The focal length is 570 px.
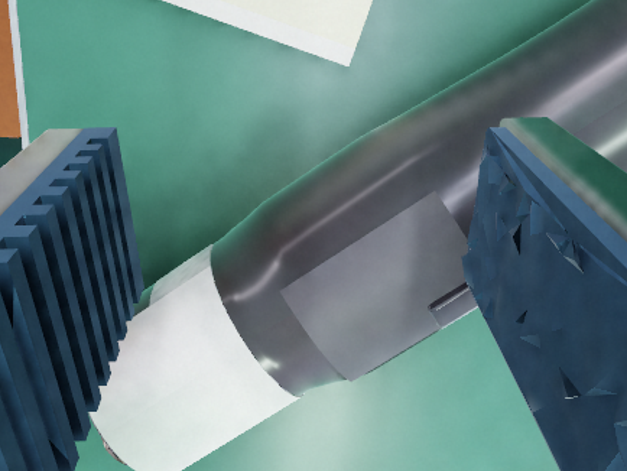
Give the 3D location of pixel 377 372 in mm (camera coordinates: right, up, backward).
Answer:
(17, -37, -155)

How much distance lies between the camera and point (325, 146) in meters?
0.136

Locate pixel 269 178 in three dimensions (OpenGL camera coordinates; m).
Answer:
(-0.011, 0.014, -0.138)

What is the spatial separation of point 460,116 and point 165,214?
7.4 cm

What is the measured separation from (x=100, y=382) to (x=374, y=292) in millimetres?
51

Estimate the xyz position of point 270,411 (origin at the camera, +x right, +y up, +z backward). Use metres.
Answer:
(-0.009, -0.035, -0.115)

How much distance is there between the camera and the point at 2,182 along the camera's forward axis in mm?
55

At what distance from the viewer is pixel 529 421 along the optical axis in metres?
0.162

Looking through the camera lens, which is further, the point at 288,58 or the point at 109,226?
the point at 288,58

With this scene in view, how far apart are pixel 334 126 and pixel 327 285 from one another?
1.92 inches

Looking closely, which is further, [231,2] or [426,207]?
[231,2]

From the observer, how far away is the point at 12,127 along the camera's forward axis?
61.4 centimetres

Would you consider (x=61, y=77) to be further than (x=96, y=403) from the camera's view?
Yes

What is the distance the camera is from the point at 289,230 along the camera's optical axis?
0.344 feet

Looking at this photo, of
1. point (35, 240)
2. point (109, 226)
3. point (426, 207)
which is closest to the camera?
point (35, 240)

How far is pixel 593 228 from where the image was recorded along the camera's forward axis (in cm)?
4.8

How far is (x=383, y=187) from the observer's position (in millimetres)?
101

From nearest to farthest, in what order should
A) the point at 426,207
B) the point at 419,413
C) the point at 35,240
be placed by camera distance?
the point at 35,240 < the point at 426,207 < the point at 419,413

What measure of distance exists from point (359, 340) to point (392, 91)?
61mm

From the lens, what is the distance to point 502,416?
0.161m

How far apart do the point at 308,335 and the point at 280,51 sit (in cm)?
6.6

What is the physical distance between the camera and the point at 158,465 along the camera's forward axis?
0.112 meters
